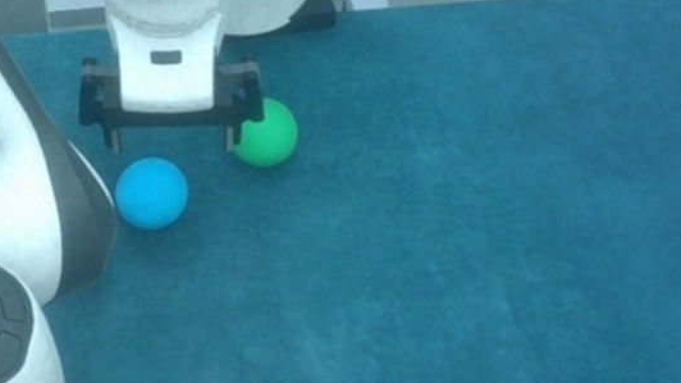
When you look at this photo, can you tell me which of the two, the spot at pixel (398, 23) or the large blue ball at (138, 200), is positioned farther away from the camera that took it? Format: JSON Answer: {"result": "spot at pixel (398, 23)"}
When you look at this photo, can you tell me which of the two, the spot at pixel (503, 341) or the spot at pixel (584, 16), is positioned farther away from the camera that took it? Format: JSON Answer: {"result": "spot at pixel (584, 16)"}
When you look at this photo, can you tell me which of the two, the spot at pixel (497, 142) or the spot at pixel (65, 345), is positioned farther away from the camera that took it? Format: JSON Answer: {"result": "spot at pixel (497, 142)"}
